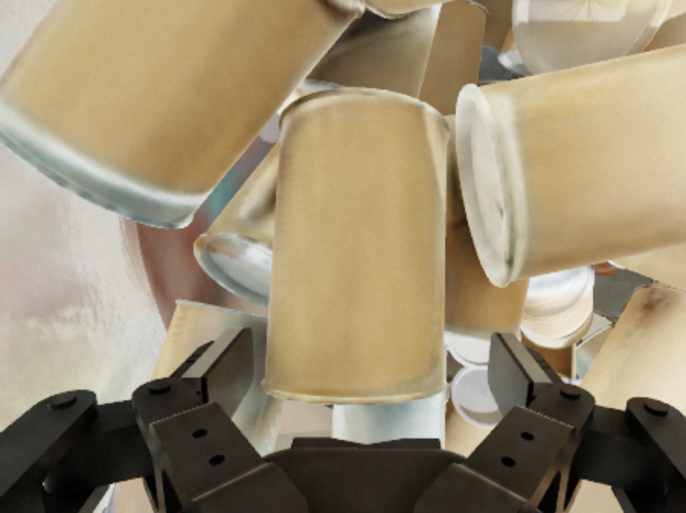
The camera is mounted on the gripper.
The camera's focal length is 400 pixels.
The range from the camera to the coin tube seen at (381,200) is 4.9 in.
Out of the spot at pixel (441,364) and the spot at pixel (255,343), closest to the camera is the spot at pixel (441,364).
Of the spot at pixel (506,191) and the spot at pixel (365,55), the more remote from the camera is the spot at pixel (365,55).
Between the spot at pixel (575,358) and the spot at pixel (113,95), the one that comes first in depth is the spot at pixel (113,95).
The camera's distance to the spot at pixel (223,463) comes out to 2.8 in.
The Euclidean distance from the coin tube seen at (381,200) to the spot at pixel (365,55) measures 2.8 in.
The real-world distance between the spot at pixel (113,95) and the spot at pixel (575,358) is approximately 14.7 in.
